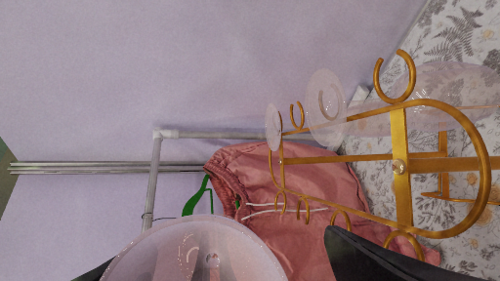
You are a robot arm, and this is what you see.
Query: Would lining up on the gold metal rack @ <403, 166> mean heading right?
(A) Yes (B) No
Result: A
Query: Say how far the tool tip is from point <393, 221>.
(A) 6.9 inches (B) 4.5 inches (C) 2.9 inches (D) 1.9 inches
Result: B
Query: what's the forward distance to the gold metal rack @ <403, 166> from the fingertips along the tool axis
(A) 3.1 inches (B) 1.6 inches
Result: B
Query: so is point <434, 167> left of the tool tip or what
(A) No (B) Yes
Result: A
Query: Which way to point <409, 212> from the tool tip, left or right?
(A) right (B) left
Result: A
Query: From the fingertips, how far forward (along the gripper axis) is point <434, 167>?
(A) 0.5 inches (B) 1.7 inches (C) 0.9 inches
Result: B
